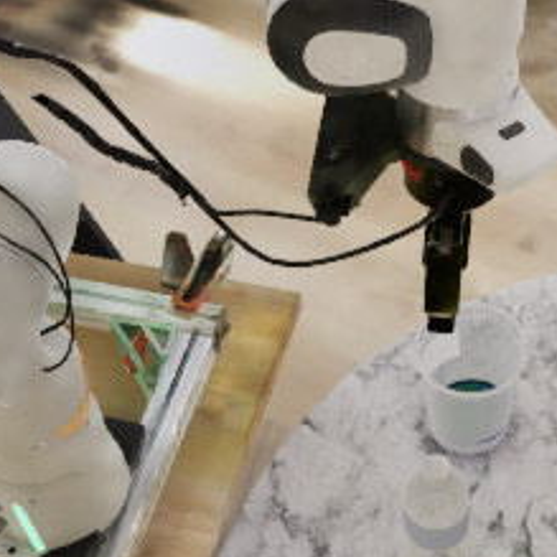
Which is nearer to the camera, would you say: point (385,296) or point (492,36)? point (492,36)
Which is nearer to the camera, would you say: point (230,352) or point (291,375)? point (230,352)
Which is nearer to the camera, would you say: point (481,530) or point (392,77)? point (392,77)
Point (67,377) closer than 0.58 m to the lens? Reply YES or NO. NO
